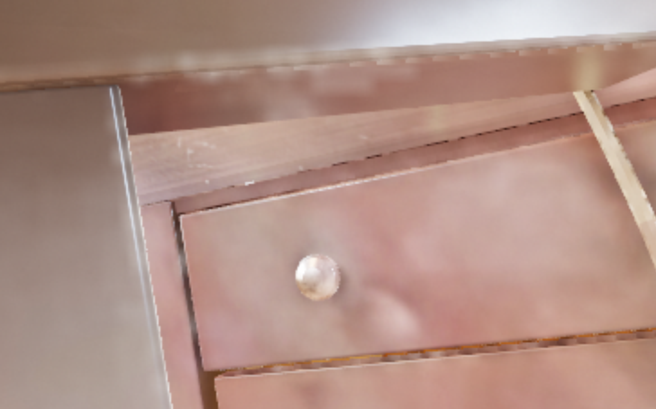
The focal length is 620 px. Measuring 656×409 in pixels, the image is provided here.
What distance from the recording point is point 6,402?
5.02 inches

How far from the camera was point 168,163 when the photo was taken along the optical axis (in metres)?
0.376

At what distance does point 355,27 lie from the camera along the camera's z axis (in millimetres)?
159

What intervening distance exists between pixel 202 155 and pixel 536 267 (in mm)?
197

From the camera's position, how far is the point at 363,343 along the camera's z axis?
351 mm

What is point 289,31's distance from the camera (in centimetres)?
15.3

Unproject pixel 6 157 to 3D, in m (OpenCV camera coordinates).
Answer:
(-0.069, -0.010, 0.134)

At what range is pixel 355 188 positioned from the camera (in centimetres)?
35.3

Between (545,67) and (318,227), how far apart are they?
7.19 inches

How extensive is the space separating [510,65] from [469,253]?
15.5 centimetres

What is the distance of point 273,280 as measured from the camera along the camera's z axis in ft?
1.213

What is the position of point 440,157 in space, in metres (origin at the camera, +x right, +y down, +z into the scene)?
(0.061, -0.025, 0.339)

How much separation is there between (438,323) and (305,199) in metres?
0.103

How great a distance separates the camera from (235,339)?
1.240 ft

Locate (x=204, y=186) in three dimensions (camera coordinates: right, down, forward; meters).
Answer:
(-0.075, -0.011, 0.378)

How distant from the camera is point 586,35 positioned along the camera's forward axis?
185mm
